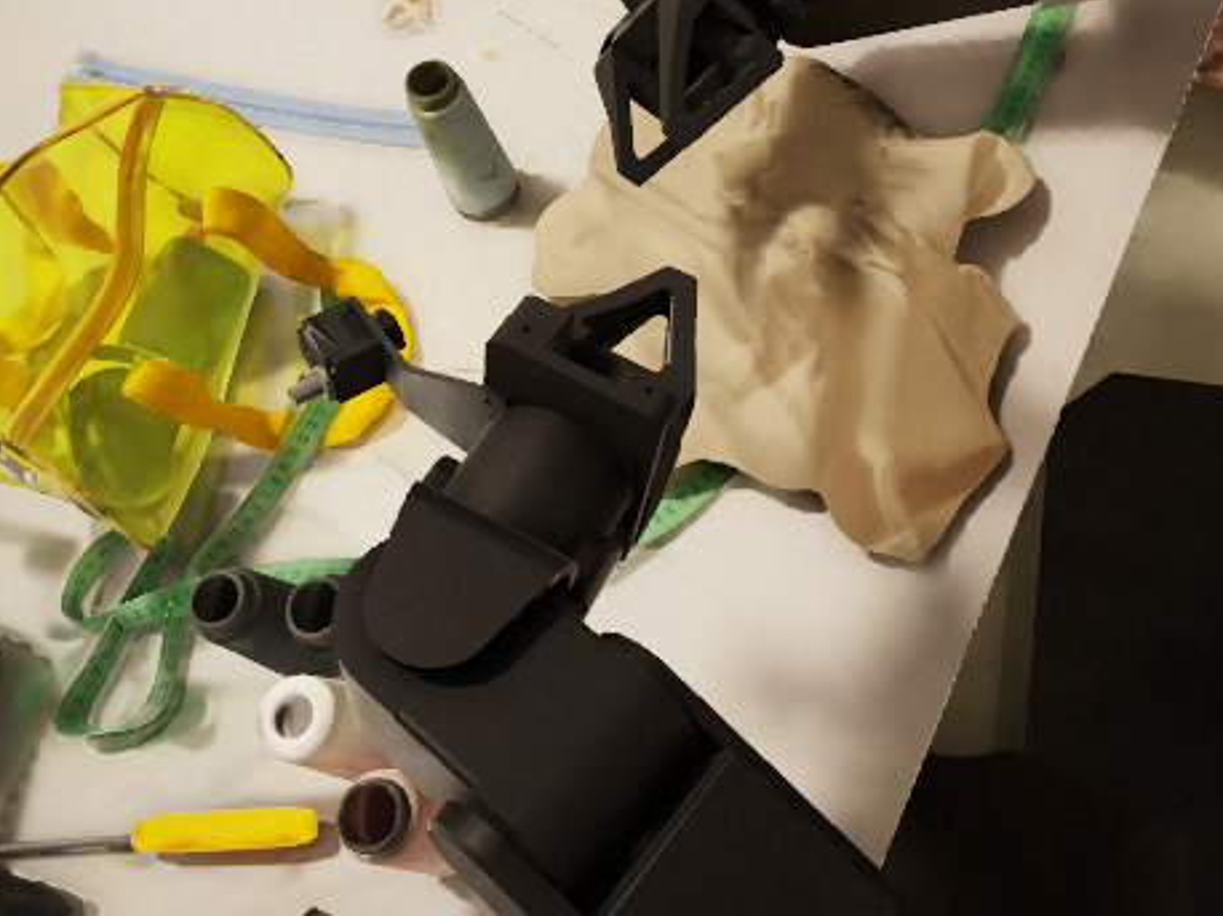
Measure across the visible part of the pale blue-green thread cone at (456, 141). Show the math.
Real size ≈ 4.1 cm
Edges: (430, 155), (489, 125)
Size in the image = sqrt((489 - 430)^2 + (155 - 125)^2) = 66 px
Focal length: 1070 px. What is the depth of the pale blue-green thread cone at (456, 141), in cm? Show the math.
Distance = focal length * real size / size in the image = 1070 * 4.1 / 66 = 66.5 cm
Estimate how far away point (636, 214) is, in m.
0.650
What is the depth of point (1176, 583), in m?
1.075
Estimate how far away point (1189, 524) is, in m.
1.095
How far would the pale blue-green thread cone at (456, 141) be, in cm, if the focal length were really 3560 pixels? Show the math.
Distance = focal length * real size / size in the image = 3560 * 4.1 / 66 = 221.2 cm
